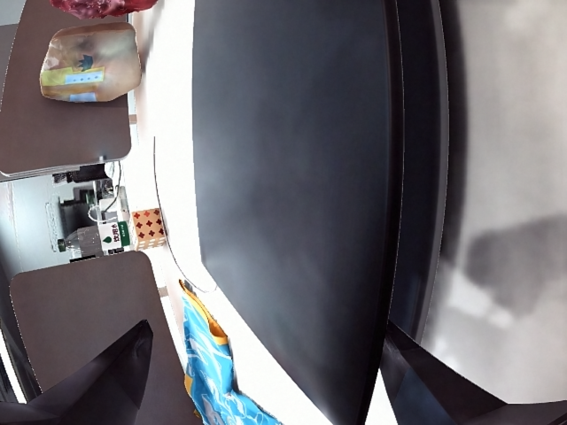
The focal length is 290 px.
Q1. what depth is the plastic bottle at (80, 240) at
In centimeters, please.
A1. The plastic bottle at (80, 240) sits about 55.5 cm away.

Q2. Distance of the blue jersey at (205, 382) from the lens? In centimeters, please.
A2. About 50.1 cm from the camera.

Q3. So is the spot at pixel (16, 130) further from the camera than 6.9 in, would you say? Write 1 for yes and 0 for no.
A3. 1

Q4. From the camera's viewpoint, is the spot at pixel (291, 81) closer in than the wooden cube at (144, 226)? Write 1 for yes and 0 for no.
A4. 1

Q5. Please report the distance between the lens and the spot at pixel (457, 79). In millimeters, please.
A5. That's 109 mm.

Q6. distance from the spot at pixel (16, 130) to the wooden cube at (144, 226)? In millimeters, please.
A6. Somewhere around 389 mm.

